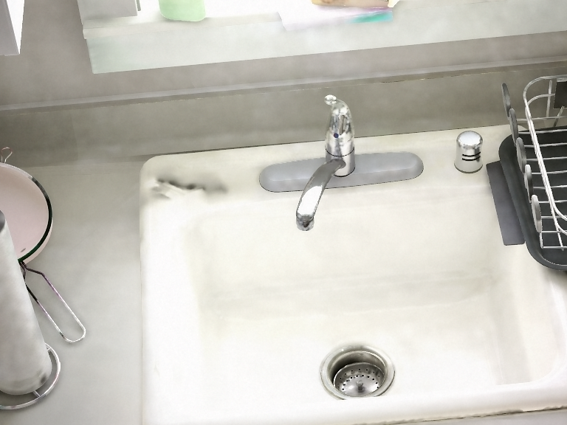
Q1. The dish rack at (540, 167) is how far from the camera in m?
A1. 2.15 meters

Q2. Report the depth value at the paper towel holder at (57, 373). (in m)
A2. 2.03 meters

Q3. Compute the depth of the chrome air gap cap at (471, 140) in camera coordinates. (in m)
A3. 2.23 meters

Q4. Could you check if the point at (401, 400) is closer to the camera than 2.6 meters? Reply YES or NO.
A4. YES

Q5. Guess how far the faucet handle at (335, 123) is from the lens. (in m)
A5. 2.18 meters

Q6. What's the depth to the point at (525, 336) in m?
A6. 2.20 meters

